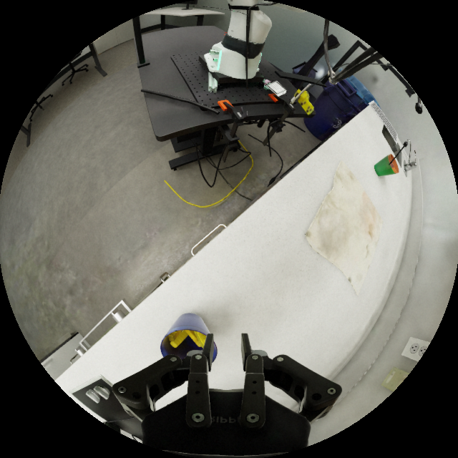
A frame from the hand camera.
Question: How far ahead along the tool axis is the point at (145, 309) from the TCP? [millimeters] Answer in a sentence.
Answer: Projected onto the approach axis, the distance from the fingertips to the point at (145, 309) comes to 102 millimeters.

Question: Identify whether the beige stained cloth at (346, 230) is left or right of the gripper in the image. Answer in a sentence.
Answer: The beige stained cloth at (346, 230) lies to the gripper's right.

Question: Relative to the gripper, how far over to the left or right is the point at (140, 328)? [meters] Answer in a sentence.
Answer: The lateral move that lines the hand up with the point at (140, 328) is 0.164 meters to the left.

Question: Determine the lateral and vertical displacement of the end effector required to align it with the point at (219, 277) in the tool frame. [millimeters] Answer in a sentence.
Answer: To center the point at (219, 277) on the tool axis, the gripper moves 15 millimeters to the left and 41 millimeters up.

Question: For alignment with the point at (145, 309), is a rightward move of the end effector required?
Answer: No.

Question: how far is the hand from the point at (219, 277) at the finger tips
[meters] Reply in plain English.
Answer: Straight-line range from the fingertips to the point at (219, 277): 0.136 meters.

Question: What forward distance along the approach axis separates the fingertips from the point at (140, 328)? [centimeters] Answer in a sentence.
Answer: The along-axis distance from the fingertips to the point at (140, 328) works out to 9.9 centimeters.

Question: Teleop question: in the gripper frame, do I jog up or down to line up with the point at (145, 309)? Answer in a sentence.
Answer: To aim directly at the point at (145, 309), the end effector must shift, in its own frame, down.

